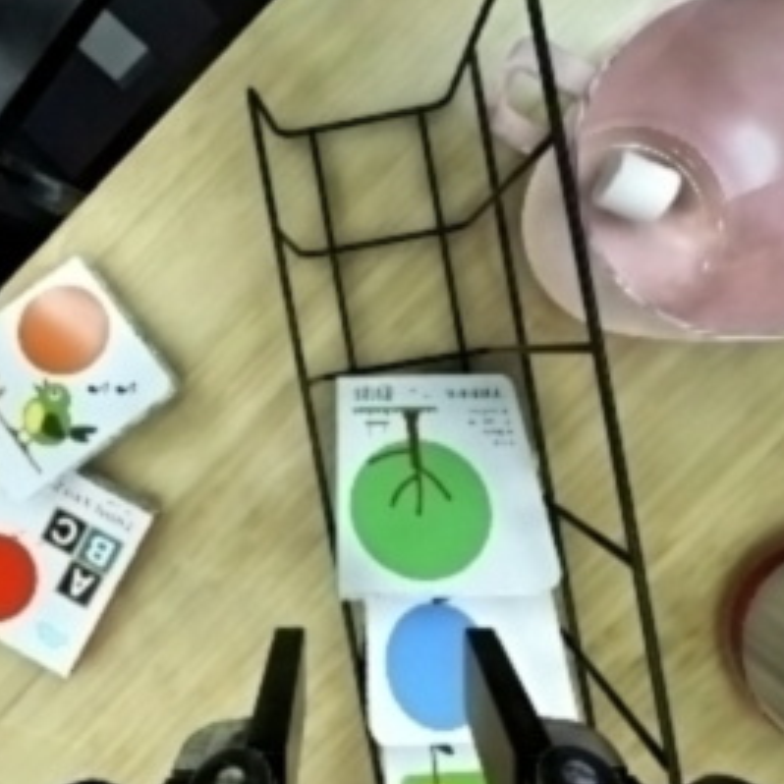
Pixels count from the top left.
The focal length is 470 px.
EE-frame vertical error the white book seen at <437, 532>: 0.2 centimeters up
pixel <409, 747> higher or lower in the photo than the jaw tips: lower
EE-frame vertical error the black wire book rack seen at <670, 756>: 4.9 centimeters down
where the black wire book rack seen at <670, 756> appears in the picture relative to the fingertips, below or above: below
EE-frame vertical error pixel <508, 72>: 18.4 centimeters up
